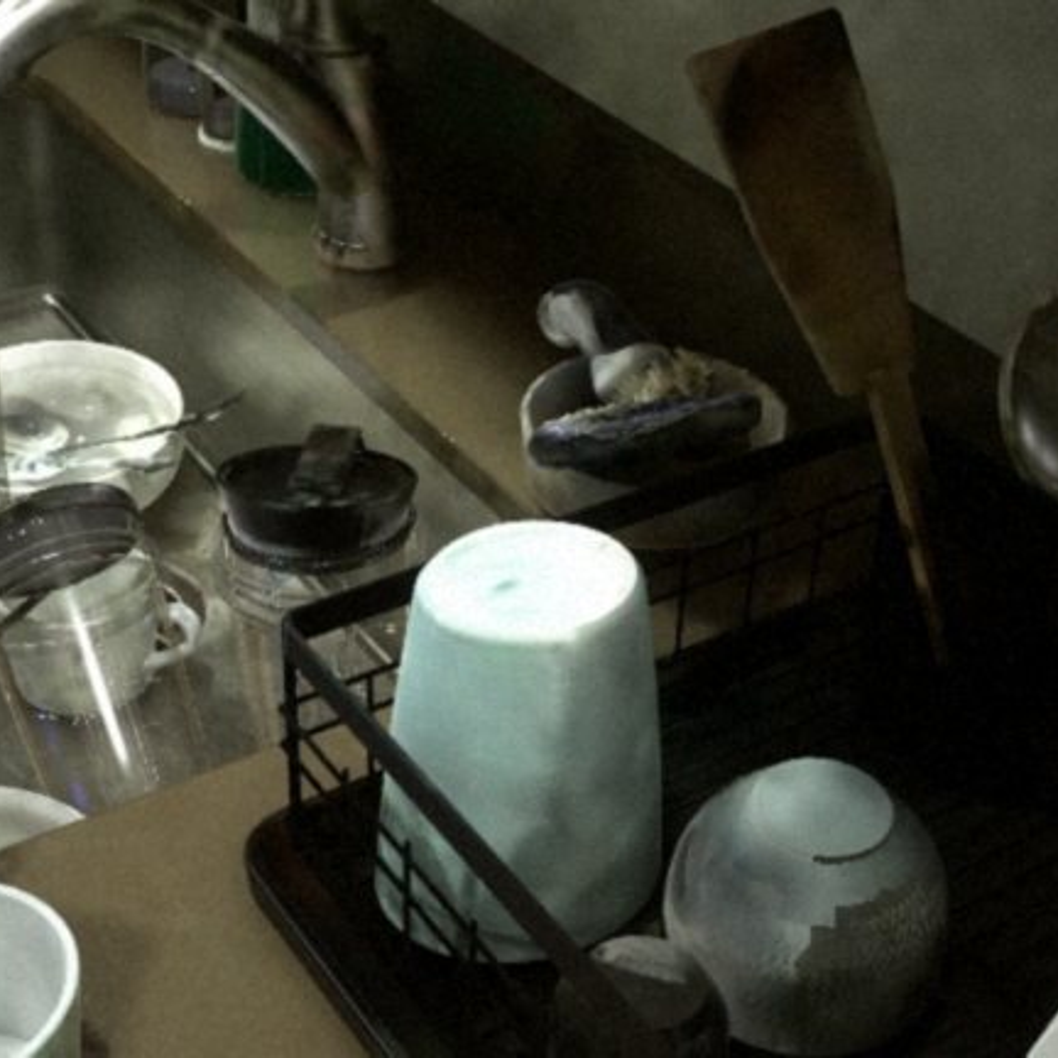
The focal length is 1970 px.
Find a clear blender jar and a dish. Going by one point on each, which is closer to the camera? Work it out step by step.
Clear blender jar: at (138, 718), depth ~ 94.3 cm
Dish: at (784, 931), depth ~ 63.7 cm
Depths: 63.7 < 94.3
Closer to the camera: dish
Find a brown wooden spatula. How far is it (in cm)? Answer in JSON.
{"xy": [767, 123], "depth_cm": 71.8}
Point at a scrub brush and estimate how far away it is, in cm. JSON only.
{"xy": [613, 356], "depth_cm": 94.0}
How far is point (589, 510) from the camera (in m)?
0.745
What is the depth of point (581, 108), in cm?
109.7
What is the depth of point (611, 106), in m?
1.095
